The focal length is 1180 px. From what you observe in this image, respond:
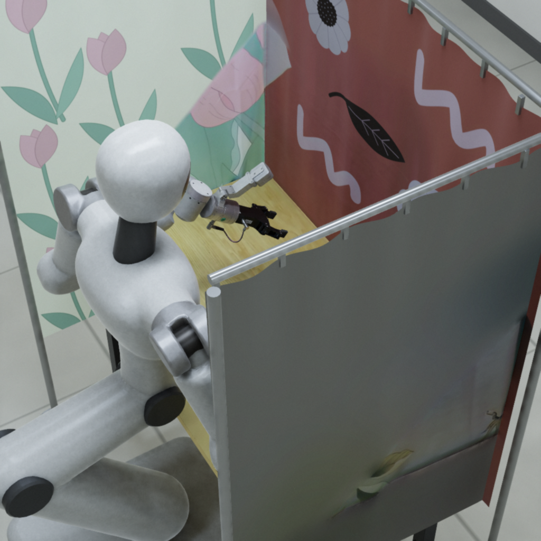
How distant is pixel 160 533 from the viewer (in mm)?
2902

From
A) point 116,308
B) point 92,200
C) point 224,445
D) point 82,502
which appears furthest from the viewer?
point 82,502

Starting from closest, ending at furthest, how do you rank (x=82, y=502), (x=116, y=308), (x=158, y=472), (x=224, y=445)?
(x=224, y=445)
(x=116, y=308)
(x=82, y=502)
(x=158, y=472)

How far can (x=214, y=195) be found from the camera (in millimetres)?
2750

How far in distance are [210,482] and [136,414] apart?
62.5cm

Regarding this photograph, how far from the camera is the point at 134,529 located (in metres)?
2.828

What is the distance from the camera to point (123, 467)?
2.799m

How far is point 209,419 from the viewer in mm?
2299

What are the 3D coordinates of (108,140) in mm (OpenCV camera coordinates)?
(-295, -237, 2157)

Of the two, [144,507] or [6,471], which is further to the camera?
[144,507]

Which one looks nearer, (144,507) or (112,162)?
(112,162)

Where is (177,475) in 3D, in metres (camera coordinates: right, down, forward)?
(-0.248, 0.544, 3.147)

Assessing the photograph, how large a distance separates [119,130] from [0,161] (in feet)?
2.468

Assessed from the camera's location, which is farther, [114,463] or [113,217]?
[114,463]

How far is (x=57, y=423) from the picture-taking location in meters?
2.539

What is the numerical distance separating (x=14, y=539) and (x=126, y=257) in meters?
1.086

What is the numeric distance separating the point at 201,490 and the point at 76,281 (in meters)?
0.730

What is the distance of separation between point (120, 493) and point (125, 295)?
2.183ft

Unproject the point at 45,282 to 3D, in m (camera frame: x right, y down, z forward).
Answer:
(-0.513, 0.028, 2.695)

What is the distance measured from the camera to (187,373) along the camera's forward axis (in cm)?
223.8

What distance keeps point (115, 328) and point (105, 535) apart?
3.002 ft

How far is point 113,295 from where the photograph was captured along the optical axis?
2282 millimetres

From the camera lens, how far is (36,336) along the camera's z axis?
3.281 meters
